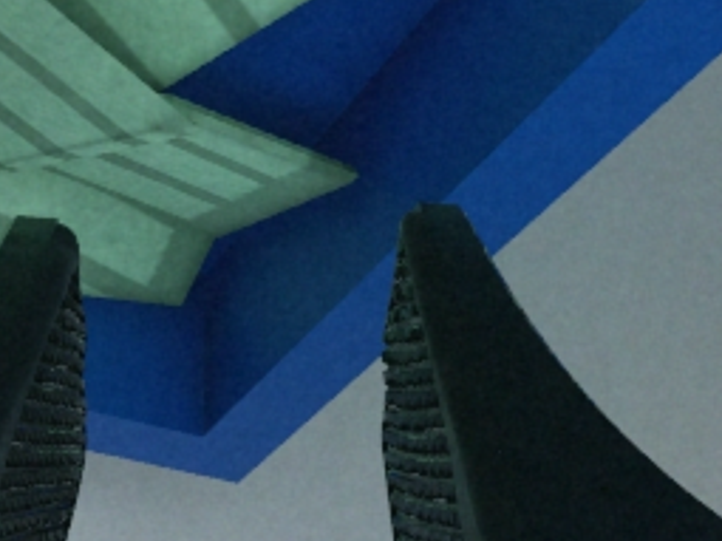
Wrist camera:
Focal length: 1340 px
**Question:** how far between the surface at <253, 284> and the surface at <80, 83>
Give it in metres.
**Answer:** ~0.098 m

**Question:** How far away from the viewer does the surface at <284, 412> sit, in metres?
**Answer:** ~0.361 m

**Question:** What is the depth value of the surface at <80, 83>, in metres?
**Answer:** ~0.286 m

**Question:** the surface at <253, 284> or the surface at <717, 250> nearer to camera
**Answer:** the surface at <253, 284>

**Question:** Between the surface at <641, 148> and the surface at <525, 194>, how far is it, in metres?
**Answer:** ~0.385 m

